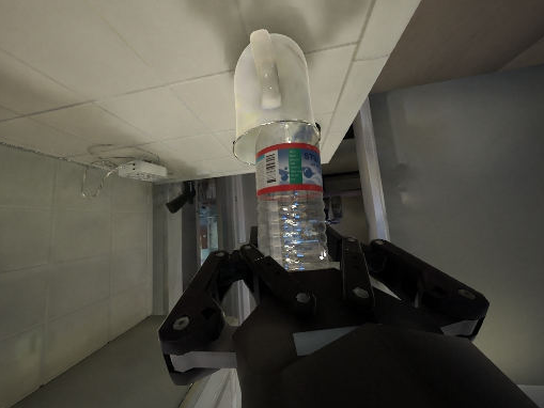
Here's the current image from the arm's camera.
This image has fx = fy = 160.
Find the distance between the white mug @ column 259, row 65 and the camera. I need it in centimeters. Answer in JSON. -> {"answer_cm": 9.9}
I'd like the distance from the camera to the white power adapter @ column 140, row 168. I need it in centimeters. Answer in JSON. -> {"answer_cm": 36.6}
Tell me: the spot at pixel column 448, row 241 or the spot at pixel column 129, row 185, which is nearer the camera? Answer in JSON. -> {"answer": "spot at pixel column 129, row 185"}
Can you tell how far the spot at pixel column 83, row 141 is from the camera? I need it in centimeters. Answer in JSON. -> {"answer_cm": 29.8}
